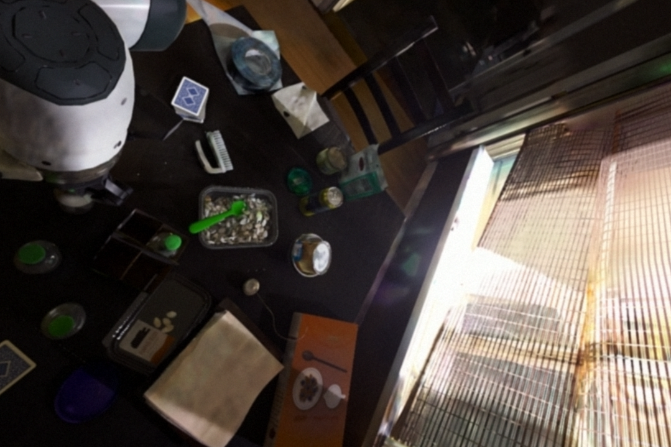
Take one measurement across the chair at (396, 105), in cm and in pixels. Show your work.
Real size ~ 40.1 cm
Edge pixels: (373, 56), (412, 139)
Apparent size = sqrt((412 - 373)**2 + (139 - 56)**2) = 92 px
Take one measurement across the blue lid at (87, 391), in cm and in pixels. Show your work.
Real size ~ 9.0 cm
Edge pixels: (72, 371), (103, 411)
Apparent size = sqrt((103 - 72)**2 + (411 - 371)**2) = 51 px
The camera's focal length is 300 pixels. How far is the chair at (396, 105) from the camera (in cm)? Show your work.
Depth = focal length * real size / apparent size = 300 * 40.1 / 92 = 130.8 cm
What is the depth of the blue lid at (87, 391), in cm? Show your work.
Depth = focal length * real size / apparent size = 300 * 9.0 / 51 = 52.9 cm
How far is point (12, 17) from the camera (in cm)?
15.8
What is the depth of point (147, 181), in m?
0.660
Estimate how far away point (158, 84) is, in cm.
72.5
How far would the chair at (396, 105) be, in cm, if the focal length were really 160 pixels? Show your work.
Depth = focal length * real size / apparent size = 160 * 40.1 / 92 = 69.7 cm
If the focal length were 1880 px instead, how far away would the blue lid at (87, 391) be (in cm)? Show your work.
Depth = focal length * real size / apparent size = 1880 * 9.0 / 51 = 331.8 cm
